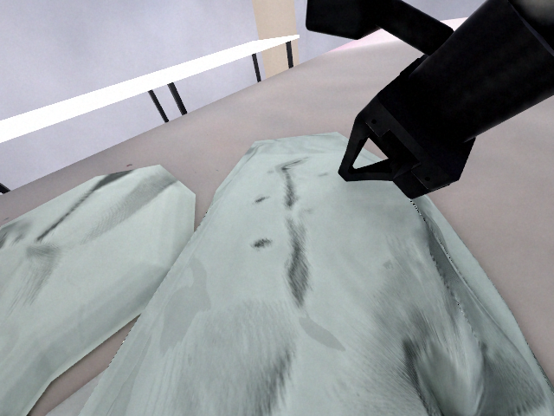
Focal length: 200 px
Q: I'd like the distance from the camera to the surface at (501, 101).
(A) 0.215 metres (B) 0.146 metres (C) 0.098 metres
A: C
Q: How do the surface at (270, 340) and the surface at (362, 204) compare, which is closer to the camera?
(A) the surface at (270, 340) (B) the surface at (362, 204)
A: A
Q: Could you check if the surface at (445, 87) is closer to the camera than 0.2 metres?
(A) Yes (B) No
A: A
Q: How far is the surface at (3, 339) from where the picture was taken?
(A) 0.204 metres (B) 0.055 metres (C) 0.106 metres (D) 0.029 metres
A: A
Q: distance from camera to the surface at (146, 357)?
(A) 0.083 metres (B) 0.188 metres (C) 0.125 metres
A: C
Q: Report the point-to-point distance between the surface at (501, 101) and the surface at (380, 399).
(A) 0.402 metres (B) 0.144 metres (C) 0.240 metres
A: B
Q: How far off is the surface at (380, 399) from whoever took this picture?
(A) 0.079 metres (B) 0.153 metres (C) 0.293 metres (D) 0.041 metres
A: A
